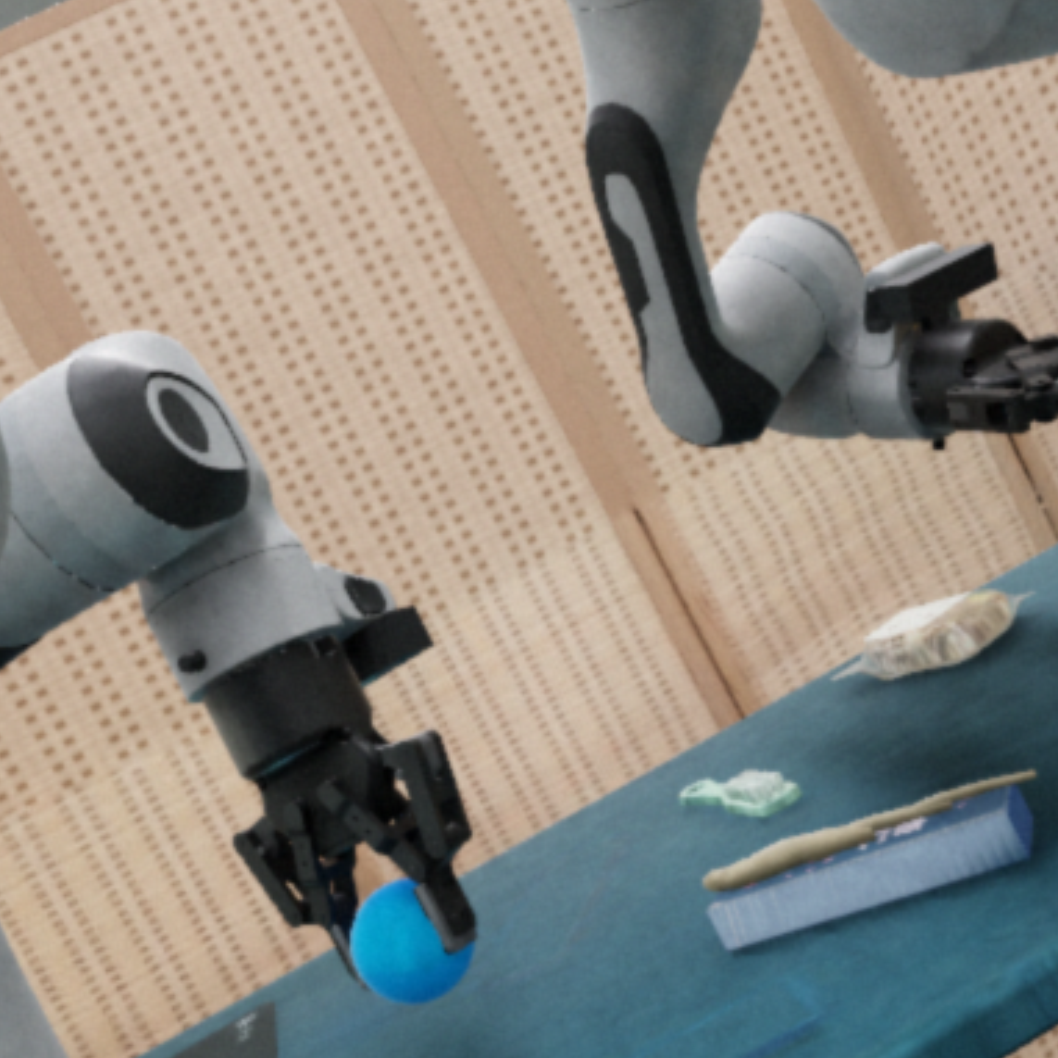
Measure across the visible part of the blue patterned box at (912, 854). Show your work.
Physical size ≈ 16.6 cm
Opposite edges: (708, 918), (1032, 818)
Apparent size = √((1032 - 708)² + (918 - 818)²) = 339 px
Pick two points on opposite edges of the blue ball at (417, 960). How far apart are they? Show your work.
Physical size ≈ 6.0 cm
Opposite edges: (364, 904), (447, 991)
Apparent size = √((447 - 364)² + (991 - 904)²) = 120 px
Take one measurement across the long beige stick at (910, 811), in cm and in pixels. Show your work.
Physical size ≈ 17.6 cm
Opposite edges: (702, 885), (1032, 769)
Apparent size = √((1032 - 702)² + (885 - 769)²) = 350 px
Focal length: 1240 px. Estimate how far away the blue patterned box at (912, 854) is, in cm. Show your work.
Depth = focal length · physical size / apparent size = 1240 · 16.6 / 339 = 60.7 cm
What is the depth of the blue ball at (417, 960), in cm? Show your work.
Depth = focal length · physical size / apparent size = 1240 · 6.0 / 120 = 62.0 cm
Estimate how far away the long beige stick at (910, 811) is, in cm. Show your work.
Depth = focal length · physical size / apparent size = 1240 · 17.6 / 350 = 62.4 cm
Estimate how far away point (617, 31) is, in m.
0.71
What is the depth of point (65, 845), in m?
1.29
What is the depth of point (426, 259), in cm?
135.8
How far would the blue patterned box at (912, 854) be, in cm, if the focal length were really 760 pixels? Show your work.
Depth = focal length · physical size / apparent size = 760 · 16.6 / 339 = 37.2 cm
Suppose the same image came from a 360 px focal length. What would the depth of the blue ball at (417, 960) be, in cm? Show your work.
Depth = focal length · physical size / apparent size = 360 · 6.0 / 120 = 18.0 cm
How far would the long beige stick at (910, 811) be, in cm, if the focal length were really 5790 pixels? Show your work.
Depth = focal length · physical size / apparent size = 5790 · 17.6 / 350 = 291.2 cm
